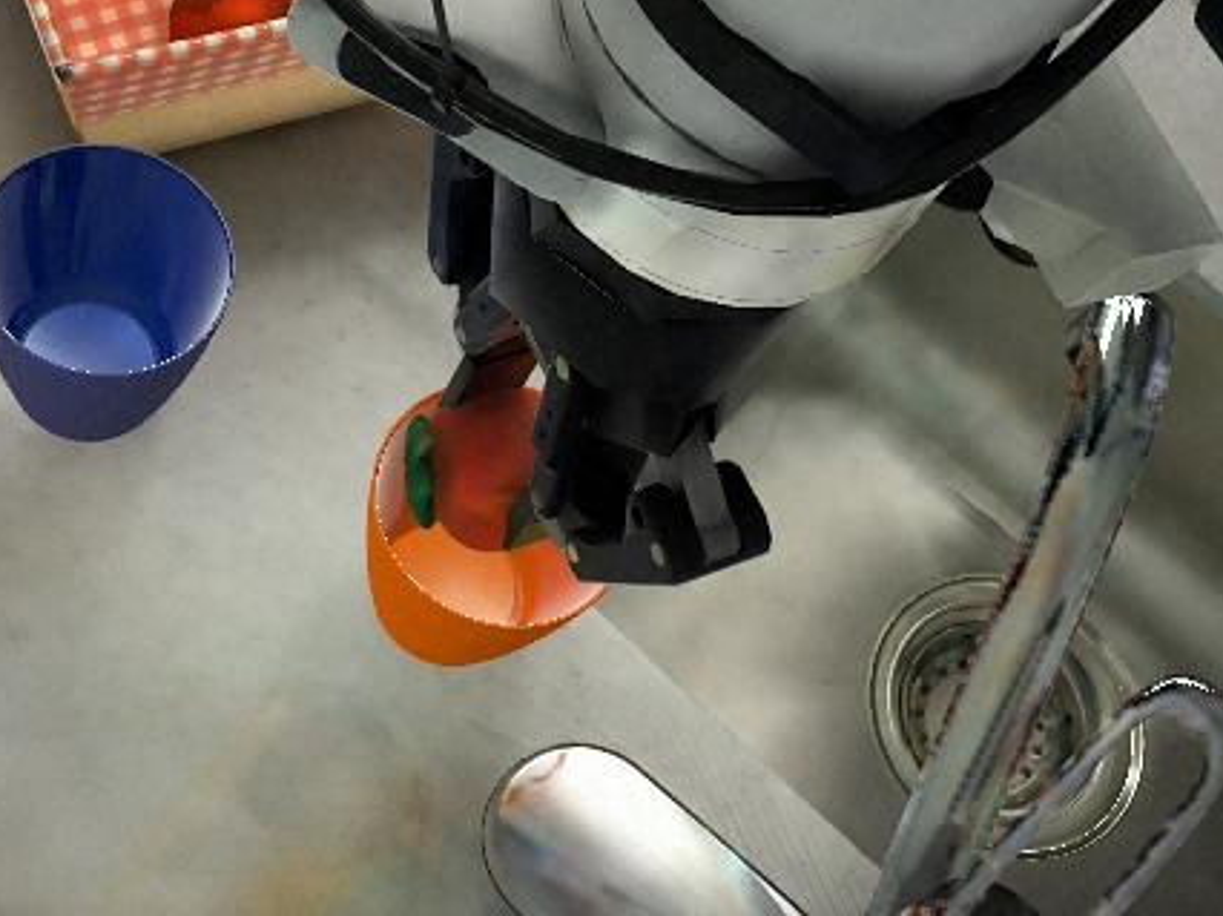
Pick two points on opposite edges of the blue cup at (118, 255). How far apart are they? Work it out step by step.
Actual size ≈ 8.0 cm
Edges: (1, 373), (193, 181)
Size in the image = √((193 - 1)² + (373 - 181)²) = 272 px
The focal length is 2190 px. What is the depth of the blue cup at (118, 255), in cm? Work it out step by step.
Distance from the camera = focal length · actual size / size in the image = 2190 · 8.0 / 272 = 64.4 cm
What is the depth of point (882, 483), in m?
0.921
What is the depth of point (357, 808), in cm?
66.2
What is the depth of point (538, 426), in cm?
52.8
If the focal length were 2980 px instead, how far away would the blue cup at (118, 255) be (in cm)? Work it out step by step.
Distance from the camera = focal length · actual size / size in the image = 2980 · 8.0 / 272 = 87.6 cm
